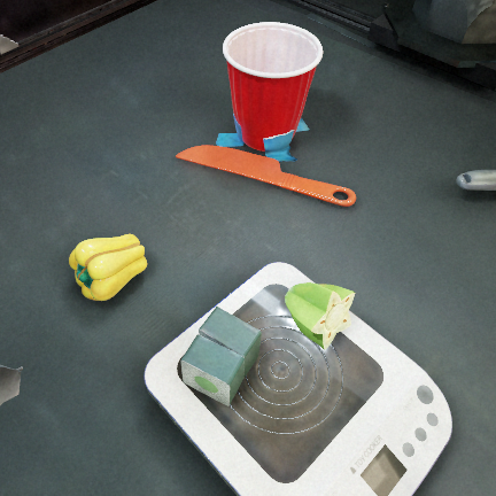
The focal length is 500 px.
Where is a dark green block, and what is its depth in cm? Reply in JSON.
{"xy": [215, 374], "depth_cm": 31.9}
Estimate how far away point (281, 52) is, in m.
0.55
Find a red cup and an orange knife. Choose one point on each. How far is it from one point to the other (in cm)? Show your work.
Red cup: at (266, 67), depth ~ 56.5 cm
Orange knife: at (318, 191), depth ~ 51.8 cm
Gap in the image plane ~ 15.1 cm
Depth gap = 56.5 - 51.8 = 4.7 cm
Distance = sqrt(gap in the image plane**2 + depth gap**2) = sqrt(15.1**2 + 4.7**2) = 15.8 cm
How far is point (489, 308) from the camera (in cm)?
43.7
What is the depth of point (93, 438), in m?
0.36
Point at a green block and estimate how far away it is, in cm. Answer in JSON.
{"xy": [232, 331], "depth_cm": 33.9}
